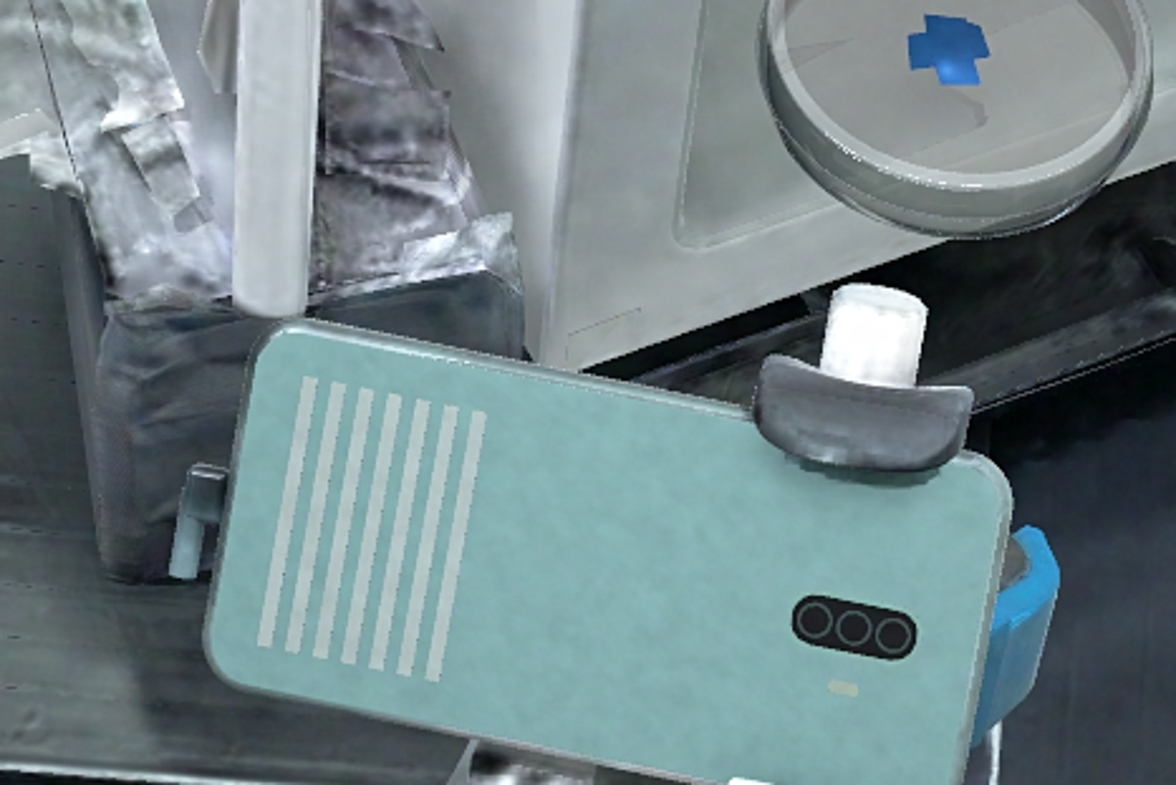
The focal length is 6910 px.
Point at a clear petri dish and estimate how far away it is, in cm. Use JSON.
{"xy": [1030, 21], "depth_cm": 164.6}
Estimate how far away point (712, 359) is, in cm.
166.0
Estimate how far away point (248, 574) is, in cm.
134.5
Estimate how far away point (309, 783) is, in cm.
160.9
